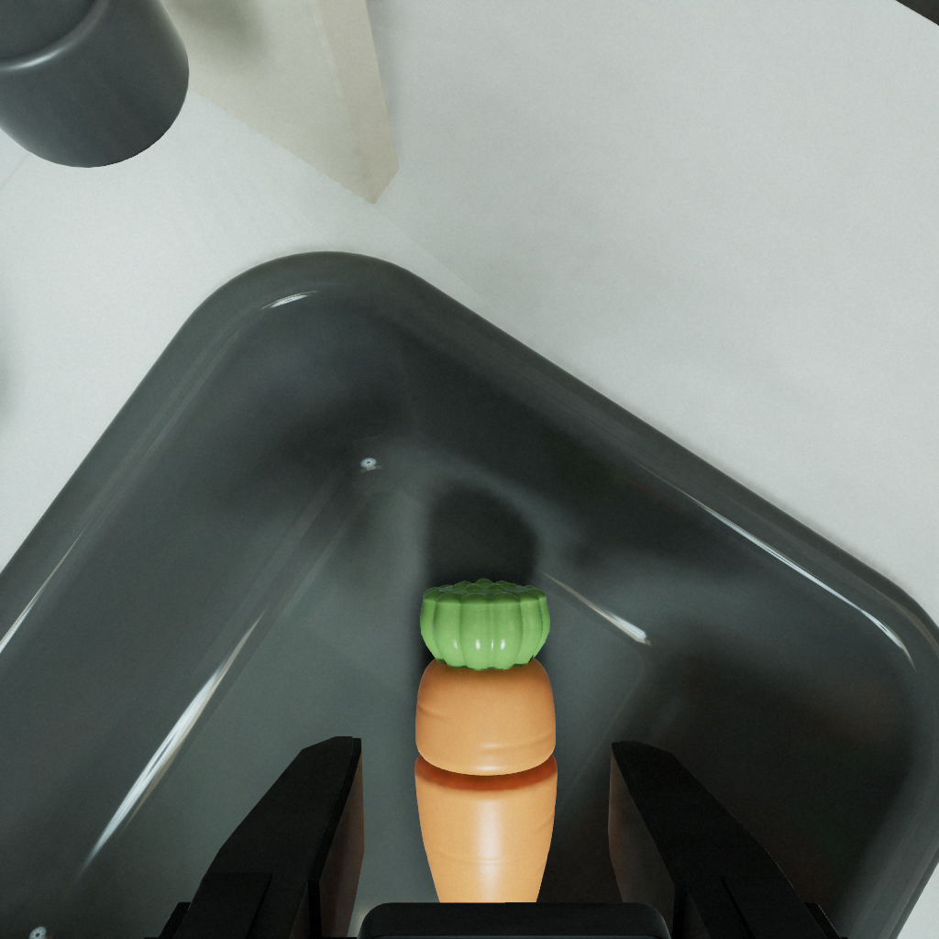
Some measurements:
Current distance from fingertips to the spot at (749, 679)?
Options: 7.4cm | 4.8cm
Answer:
7.4cm
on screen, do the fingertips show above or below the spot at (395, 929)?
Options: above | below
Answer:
above
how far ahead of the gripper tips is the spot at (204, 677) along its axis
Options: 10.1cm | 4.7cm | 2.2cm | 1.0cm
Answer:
4.7cm
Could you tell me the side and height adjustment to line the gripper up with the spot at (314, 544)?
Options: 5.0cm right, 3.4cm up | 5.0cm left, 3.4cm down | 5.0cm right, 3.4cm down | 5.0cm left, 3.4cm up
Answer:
5.0cm left, 3.4cm up
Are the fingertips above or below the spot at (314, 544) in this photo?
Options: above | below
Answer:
below
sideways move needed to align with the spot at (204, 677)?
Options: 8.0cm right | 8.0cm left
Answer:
8.0cm left
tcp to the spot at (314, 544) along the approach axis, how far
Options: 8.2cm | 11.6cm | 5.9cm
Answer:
5.9cm
